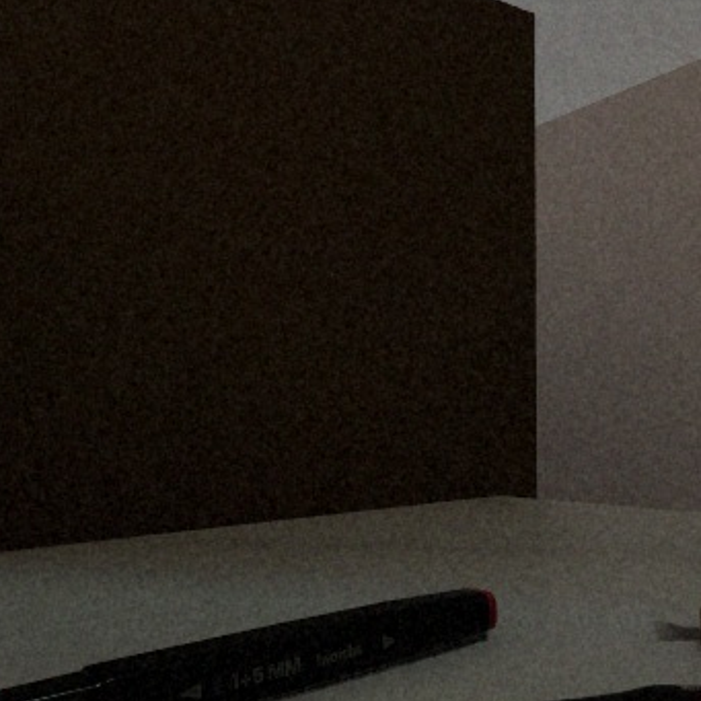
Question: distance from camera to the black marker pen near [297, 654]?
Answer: 19.0cm

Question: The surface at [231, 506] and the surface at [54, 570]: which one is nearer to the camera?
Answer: the surface at [54, 570]

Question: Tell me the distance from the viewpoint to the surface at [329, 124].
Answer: 79.2cm

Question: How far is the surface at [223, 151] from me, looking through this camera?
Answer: 71.5cm

